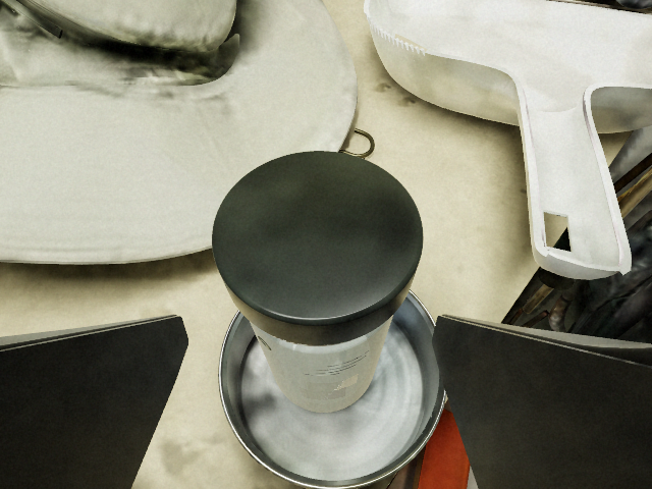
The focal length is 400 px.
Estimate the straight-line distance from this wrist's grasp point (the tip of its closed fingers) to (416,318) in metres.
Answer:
0.071

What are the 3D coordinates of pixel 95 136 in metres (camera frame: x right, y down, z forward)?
(-0.112, -0.053, 0.196)

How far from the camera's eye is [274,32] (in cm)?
27.6

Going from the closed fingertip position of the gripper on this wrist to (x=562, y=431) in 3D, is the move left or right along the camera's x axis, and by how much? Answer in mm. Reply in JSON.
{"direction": "right", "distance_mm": 39}

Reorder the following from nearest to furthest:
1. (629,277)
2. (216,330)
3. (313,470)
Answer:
(313,470) < (216,330) < (629,277)

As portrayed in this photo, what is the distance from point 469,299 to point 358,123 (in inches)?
5.53

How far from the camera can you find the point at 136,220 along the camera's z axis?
185mm

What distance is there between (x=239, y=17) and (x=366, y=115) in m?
0.108

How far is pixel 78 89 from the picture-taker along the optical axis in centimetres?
20.7

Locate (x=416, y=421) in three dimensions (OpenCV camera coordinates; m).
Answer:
(0.038, 0.075, 0.170)

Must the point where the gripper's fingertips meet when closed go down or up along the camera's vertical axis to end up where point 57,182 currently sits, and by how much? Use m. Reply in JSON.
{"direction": "up", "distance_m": 0.052}

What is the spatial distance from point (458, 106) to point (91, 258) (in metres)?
0.229

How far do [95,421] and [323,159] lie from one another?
0.076m

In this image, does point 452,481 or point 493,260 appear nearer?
point 493,260

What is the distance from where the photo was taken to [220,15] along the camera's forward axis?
9.16 inches

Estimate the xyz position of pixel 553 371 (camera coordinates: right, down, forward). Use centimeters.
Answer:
(3.4, 1.9, 5.9)

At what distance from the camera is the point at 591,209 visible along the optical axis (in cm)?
16.4

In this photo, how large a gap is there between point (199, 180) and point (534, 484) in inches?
7.24

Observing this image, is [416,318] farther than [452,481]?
No

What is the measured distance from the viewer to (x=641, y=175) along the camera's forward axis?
3.125 feet

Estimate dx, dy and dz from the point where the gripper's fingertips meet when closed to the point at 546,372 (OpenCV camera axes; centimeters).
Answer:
(3.8, -0.5, -5.7)

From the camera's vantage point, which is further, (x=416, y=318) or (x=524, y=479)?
(x=416, y=318)

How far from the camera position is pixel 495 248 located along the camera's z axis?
220 mm

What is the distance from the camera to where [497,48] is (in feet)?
1.052

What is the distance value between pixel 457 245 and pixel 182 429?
0.532 ft

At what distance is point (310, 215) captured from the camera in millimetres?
96

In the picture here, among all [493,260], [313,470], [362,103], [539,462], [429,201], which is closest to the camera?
[539,462]
